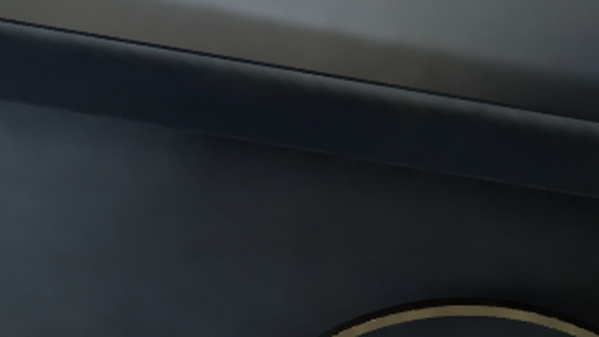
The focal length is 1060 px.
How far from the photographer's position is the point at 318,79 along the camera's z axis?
0.474ft

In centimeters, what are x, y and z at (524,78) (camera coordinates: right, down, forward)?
(2.7, -1.1, 12.6)

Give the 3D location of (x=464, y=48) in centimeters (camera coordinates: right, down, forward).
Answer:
(1.9, -1.4, 12.6)

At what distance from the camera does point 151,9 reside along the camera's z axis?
0.127 meters

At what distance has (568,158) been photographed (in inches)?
5.73

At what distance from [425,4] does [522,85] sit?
1.5 centimetres

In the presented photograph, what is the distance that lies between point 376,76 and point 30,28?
0.049 meters

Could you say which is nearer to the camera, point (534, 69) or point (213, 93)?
point (534, 69)

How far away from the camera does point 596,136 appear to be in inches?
5.68

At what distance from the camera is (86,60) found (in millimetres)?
146

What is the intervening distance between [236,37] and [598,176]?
0.055 meters

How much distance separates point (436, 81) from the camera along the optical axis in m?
0.127

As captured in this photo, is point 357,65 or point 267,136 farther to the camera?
point 267,136

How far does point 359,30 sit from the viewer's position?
0.413 feet

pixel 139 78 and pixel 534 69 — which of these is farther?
pixel 139 78

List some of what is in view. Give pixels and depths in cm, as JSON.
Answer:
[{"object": "thin gold ring", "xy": [501, 311], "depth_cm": 16.4}]

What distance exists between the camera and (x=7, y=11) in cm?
12.8
